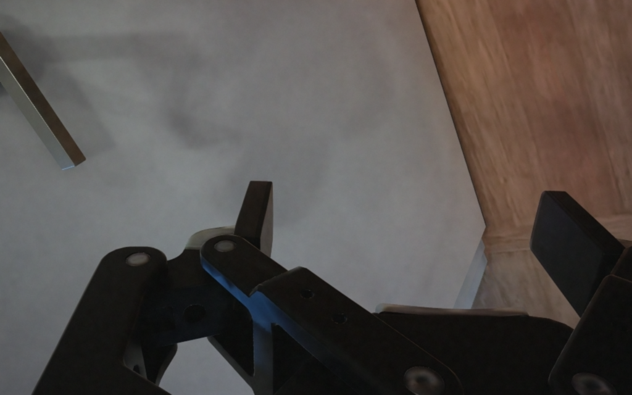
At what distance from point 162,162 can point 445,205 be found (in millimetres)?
734

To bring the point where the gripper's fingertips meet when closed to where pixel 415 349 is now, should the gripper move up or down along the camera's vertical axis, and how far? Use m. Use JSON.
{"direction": "down", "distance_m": 0.025}

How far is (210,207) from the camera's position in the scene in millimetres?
551

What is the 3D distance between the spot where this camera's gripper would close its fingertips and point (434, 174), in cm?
91.4

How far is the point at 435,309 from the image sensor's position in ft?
0.331

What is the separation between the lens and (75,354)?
0.269ft

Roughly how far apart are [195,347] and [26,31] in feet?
1.089

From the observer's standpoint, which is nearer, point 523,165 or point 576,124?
point 576,124

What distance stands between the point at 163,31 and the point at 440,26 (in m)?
0.764

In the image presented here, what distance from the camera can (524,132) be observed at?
1144 millimetres

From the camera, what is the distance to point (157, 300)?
10.8 centimetres

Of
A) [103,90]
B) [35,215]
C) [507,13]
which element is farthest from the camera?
[507,13]

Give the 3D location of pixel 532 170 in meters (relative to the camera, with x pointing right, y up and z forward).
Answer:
(0.519, 0.064, 1.182)

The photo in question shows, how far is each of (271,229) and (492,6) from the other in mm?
1054

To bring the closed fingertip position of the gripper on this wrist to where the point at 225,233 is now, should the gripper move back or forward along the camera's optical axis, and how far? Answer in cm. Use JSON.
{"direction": "back", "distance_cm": 4.2}

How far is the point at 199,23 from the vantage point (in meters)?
0.570

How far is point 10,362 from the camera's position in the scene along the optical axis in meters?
0.375

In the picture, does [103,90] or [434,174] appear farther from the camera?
[434,174]

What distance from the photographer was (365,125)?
2.781ft

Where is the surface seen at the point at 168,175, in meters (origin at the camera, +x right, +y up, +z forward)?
(-0.153, 0.023, 0.511)

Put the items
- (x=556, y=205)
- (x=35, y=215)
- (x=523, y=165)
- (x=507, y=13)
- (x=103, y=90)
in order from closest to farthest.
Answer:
(x=556, y=205)
(x=35, y=215)
(x=103, y=90)
(x=507, y=13)
(x=523, y=165)

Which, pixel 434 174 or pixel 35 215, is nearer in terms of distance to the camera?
pixel 35 215

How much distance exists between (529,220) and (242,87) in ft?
3.016

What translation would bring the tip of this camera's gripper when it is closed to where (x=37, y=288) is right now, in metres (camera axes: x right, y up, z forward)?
(-0.252, -0.073, 0.225)

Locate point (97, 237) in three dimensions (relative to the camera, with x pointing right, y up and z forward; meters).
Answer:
(-0.195, -0.036, 0.442)

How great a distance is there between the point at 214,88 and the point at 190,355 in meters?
0.298

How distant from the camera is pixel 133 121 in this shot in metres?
0.485
